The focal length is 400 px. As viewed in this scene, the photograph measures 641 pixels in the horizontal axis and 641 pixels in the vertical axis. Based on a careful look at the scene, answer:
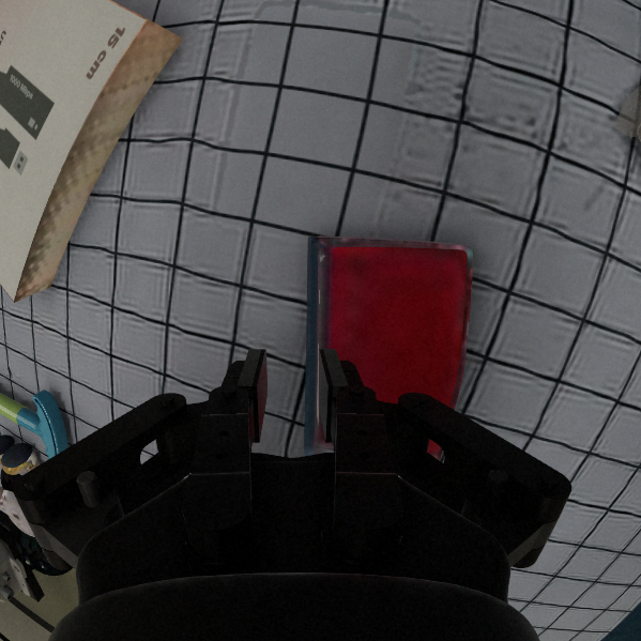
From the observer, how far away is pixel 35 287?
238mm

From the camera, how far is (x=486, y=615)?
1.14 inches

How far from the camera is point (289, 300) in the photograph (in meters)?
0.220

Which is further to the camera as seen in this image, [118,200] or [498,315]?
[118,200]

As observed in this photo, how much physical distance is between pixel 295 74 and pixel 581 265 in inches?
7.08

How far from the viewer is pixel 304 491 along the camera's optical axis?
0.077m

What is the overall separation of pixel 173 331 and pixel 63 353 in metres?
0.120

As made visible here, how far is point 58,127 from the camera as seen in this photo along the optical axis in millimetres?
176

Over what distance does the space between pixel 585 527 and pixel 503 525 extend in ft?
0.774

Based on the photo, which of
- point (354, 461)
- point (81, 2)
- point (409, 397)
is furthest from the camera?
point (81, 2)

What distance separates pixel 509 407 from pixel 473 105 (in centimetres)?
16.5

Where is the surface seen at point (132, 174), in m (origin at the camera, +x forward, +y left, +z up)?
(0.218, 0.116, 0.093)

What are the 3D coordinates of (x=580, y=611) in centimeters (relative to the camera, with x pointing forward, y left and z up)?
(24.1, -24.9, -26.1)

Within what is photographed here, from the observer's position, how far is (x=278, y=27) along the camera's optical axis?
0.176 meters

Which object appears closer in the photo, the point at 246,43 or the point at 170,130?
the point at 246,43

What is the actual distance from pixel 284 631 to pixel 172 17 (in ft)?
0.912

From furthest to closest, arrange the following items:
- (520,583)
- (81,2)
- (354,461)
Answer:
1. (520,583)
2. (81,2)
3. (354,461)

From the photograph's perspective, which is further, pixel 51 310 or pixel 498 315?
pixel 51 310

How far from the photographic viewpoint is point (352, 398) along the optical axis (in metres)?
0.116

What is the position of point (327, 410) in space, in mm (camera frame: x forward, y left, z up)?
(129, -3, -30)

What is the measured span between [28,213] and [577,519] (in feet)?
1.397

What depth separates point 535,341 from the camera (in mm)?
195

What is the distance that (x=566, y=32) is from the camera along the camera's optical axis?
0.143 meters
